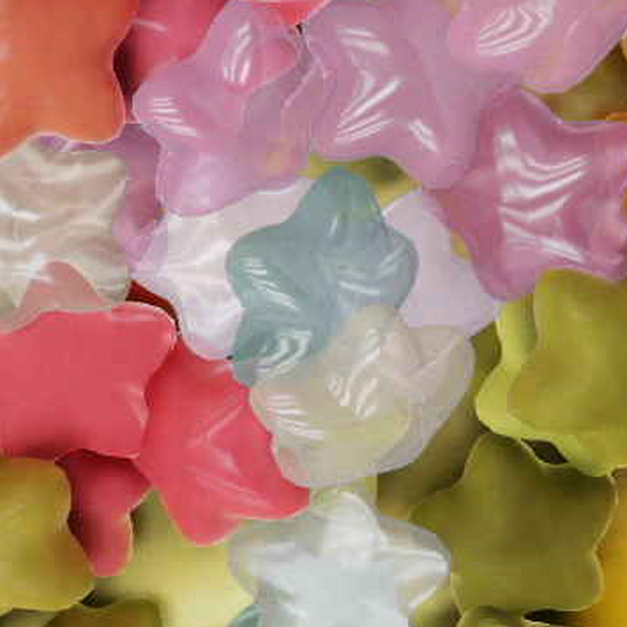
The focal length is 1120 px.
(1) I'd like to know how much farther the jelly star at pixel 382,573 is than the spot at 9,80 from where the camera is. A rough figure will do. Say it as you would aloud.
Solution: Two centimetres
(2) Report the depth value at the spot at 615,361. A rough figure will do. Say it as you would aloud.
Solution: Ten centimetres
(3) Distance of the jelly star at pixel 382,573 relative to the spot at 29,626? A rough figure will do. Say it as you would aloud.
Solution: Four centimetres
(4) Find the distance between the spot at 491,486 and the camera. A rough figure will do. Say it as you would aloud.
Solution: Eleven centimetres
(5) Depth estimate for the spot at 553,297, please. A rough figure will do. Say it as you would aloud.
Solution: Ten centimetres
